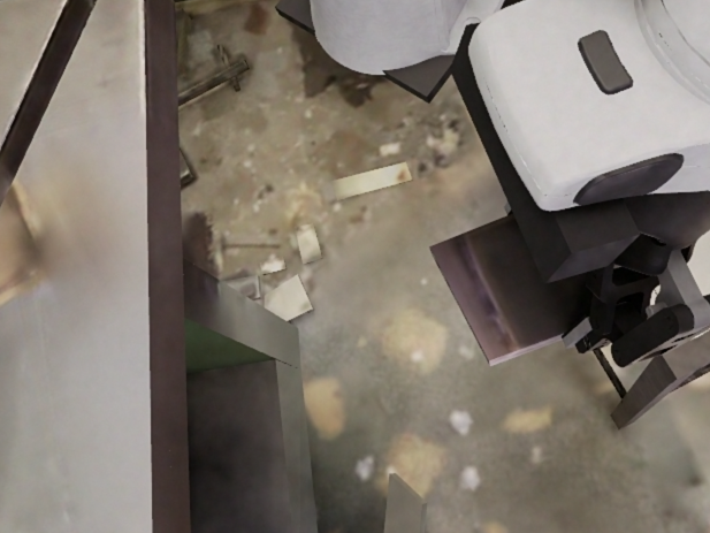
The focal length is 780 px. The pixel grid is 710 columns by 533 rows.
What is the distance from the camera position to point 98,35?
47.4 cm

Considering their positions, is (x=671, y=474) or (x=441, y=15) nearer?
(x=441, y=15)

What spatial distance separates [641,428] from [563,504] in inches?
6.18

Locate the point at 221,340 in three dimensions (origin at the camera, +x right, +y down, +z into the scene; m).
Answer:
(-0.167, 0.093, 0.988)

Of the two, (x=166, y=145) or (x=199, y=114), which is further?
(x=199, y=114)

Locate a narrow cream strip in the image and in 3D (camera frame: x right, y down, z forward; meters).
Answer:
(353, 187), at (-0.002, -0.134, 1.318)

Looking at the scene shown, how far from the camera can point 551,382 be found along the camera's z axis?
45.50 inches

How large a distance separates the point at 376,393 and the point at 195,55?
0.726 m

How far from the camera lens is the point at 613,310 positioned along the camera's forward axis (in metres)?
0.353

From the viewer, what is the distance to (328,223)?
4.312 ft

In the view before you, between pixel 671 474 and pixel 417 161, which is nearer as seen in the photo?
pixel 671 474

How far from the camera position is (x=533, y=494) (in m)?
1.121

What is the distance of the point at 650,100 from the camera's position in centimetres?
22.3

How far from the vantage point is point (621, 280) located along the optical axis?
0.348 meters

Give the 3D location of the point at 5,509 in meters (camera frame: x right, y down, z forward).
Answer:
(-0.178, 0.124, 0.406)

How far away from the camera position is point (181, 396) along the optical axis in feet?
1.435

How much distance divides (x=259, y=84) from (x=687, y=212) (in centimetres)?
122.2

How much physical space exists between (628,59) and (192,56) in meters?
1.345
